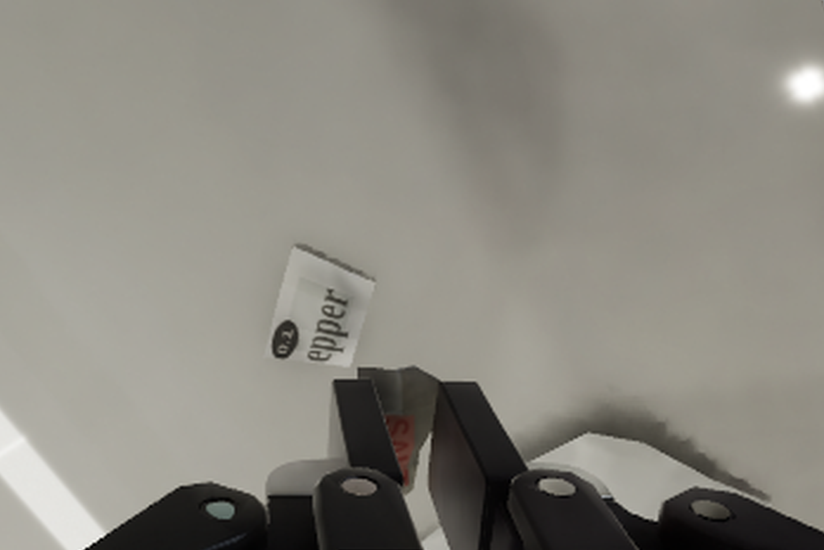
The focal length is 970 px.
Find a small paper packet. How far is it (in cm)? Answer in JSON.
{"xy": [313, 304], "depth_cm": 23.8}
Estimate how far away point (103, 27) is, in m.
0.214
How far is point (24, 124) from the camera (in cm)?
21.9
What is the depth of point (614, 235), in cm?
24.3
